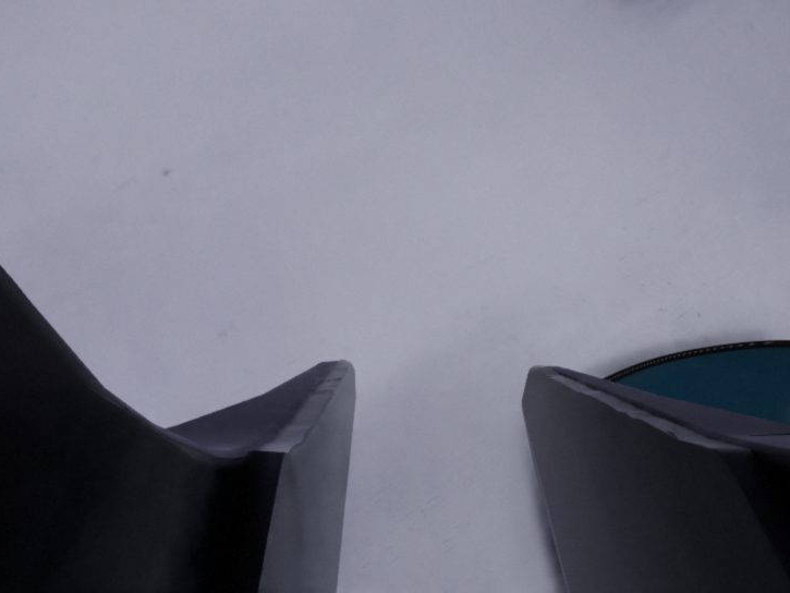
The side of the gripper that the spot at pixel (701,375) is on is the right.
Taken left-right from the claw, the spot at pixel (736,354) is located 185 mm right.
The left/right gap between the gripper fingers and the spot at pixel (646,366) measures 130 mm right.
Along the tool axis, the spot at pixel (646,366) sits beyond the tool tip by 150 mm.
